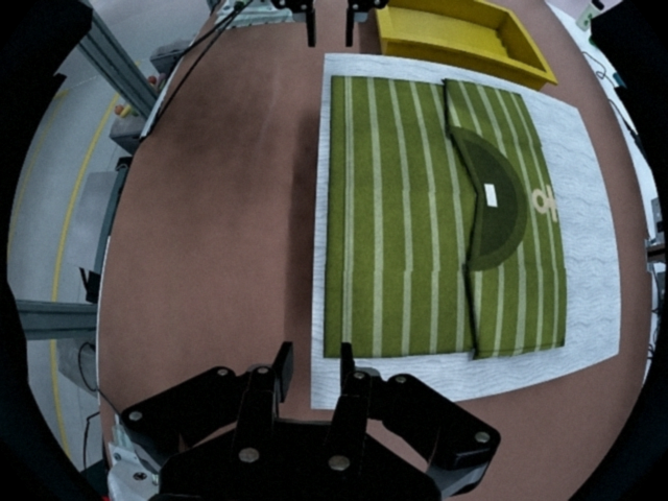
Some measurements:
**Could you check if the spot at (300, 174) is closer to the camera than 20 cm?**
No.

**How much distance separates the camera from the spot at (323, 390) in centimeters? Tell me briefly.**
About 21.1 cm.

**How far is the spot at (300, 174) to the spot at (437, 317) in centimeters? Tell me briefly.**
Straight line: 25.4 cm.

